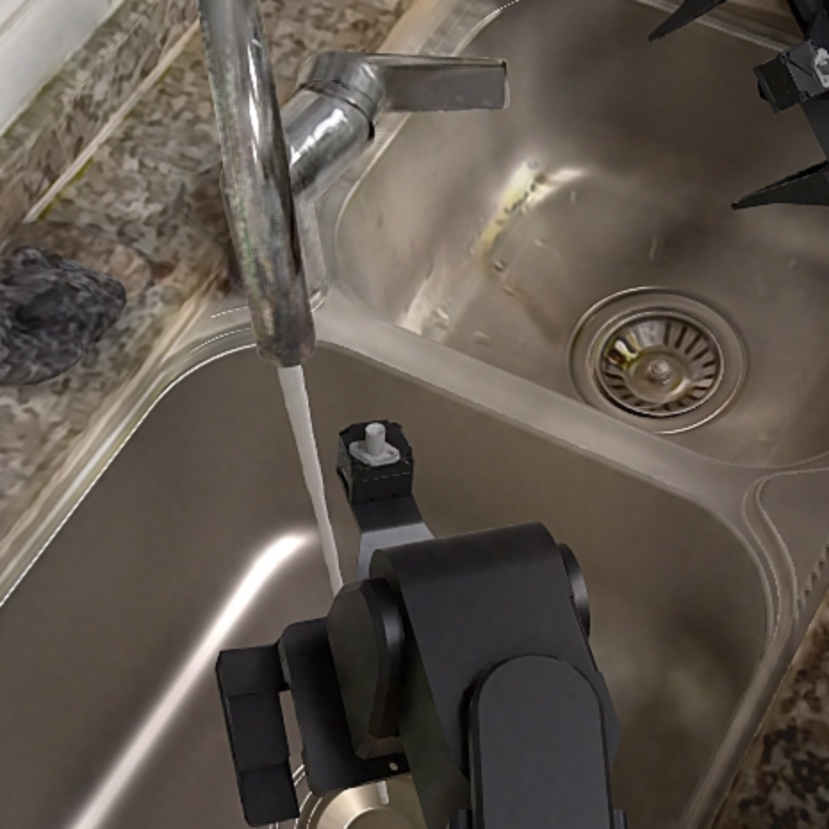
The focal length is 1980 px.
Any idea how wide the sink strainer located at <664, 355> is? 82 millimeters
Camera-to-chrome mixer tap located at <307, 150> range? 1016 millimeters
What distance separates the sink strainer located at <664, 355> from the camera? 1284 millimeters
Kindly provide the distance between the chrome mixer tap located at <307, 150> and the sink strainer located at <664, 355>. 345 millimeters
